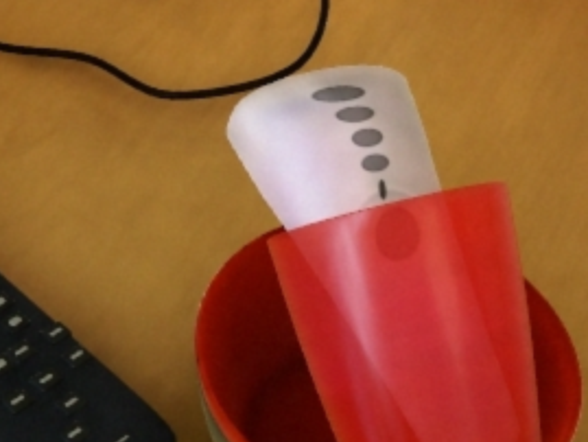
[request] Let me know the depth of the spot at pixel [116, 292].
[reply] 57.8 centimeters.
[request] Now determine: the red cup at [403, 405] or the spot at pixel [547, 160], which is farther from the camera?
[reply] The spot at pixel [547, 160].
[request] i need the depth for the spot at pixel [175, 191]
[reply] 61.8 centimeters.
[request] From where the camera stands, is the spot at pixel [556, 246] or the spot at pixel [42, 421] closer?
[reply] The spot at pixel [42, 421].
